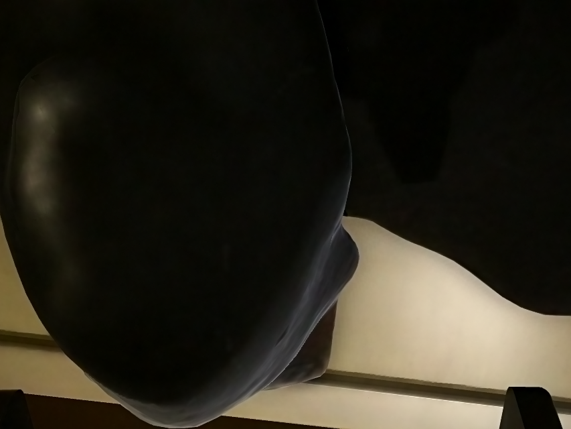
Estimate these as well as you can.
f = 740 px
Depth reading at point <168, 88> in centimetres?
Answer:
10.1 cm.
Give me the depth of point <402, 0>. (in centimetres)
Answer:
12.1 cm.
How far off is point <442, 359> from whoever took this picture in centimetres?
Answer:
20.3 cm.
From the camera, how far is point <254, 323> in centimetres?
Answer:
11.6 cm.
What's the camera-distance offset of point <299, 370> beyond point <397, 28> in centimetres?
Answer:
6.9 cm.
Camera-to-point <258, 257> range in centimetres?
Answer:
11.0 cm.
